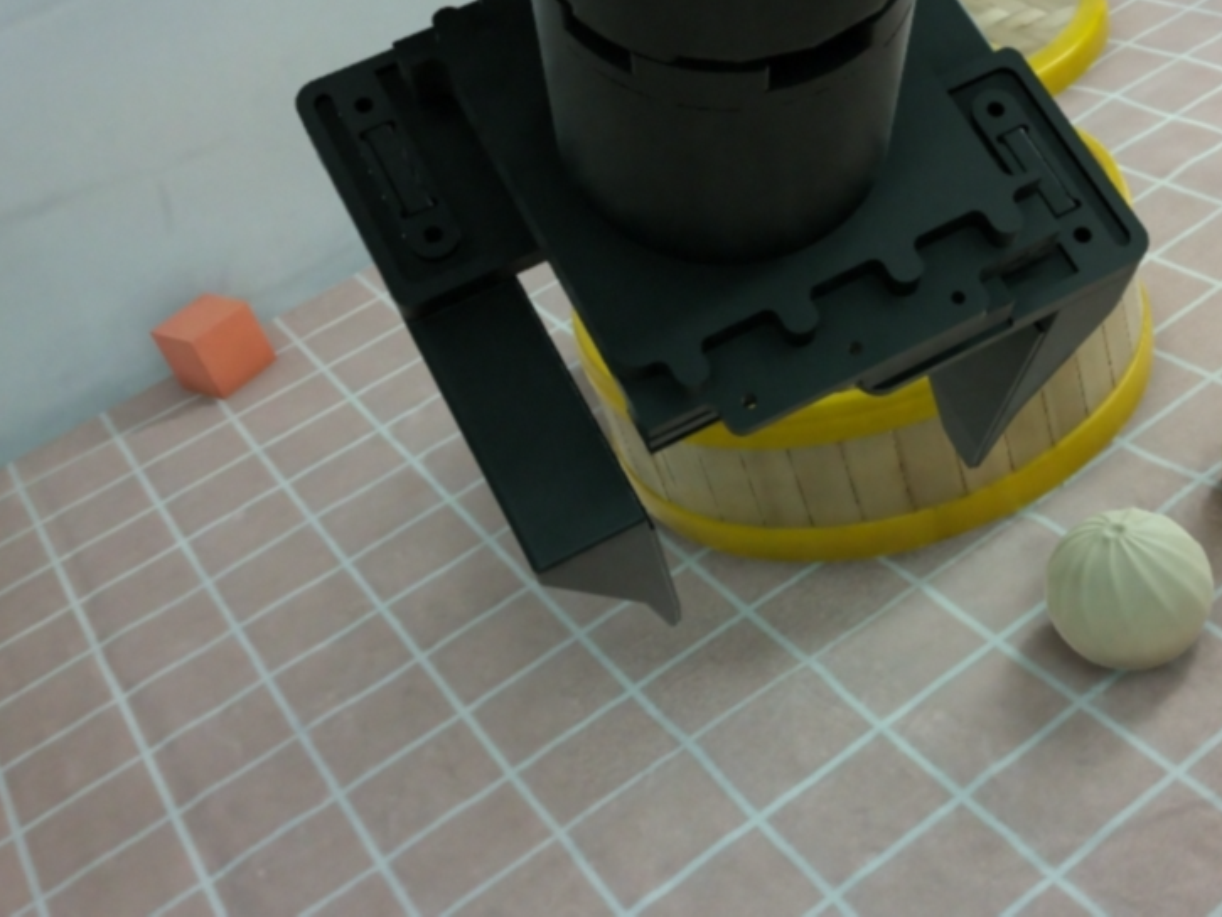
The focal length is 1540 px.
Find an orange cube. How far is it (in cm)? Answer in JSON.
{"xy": [228, 351], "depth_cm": 74.0}
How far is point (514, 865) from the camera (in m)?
0.461
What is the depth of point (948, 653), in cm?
49.3
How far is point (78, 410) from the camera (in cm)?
76.7
